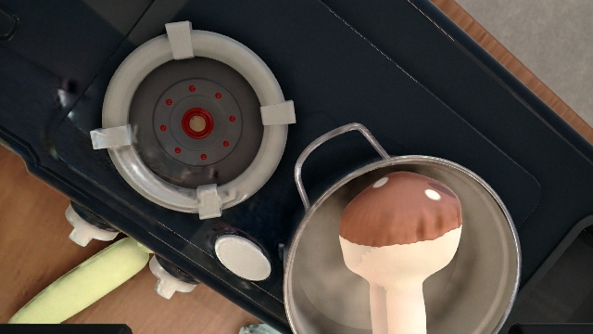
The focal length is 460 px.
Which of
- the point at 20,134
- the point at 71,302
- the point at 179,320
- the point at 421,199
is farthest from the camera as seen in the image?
the point at 179,320

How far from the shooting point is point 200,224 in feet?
0.70

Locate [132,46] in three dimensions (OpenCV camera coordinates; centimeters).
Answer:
(-6.9, -5.1, 19.6)

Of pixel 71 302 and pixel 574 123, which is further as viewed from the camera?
pixel 574 123

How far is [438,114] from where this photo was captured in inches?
8.49

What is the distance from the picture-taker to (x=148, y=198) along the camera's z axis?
20.2 cm

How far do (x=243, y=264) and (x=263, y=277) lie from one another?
0.038ft

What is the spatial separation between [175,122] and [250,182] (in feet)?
0.14

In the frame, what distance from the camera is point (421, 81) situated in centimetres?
21.5

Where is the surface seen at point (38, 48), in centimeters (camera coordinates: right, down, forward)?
(-10.9, -5.0, 19.5)

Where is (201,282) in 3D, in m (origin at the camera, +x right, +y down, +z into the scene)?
(-0.047, 0.057, 0.228)

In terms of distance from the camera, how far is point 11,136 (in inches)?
7.90

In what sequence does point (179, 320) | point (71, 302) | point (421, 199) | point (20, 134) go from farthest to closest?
1. point (179, 320)
2. point (71, 302)
3. point (20, 134)
4. point (421, 199)

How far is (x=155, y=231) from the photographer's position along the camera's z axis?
215 millimetres

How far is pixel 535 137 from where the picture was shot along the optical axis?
0.23 m

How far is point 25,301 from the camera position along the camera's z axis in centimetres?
26.0

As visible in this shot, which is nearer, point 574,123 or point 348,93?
point 348,93

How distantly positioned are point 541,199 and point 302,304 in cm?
13.1

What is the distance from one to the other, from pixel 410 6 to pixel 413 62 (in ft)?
0.08

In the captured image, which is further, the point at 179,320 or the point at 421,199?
the point at 179,320

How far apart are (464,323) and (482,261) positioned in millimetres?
29

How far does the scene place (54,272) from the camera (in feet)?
0.85

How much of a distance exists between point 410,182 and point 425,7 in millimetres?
87
